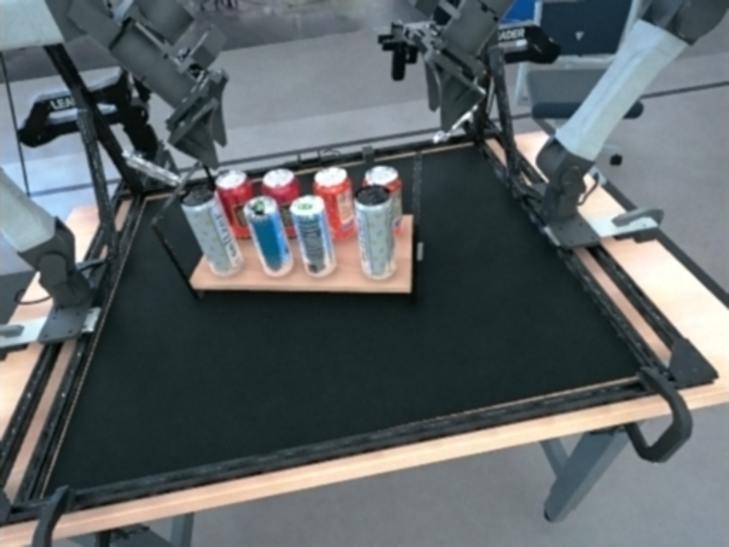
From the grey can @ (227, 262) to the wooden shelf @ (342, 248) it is 8 inches.
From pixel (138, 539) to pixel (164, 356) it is 17 inches.
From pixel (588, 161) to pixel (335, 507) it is 46 inches.
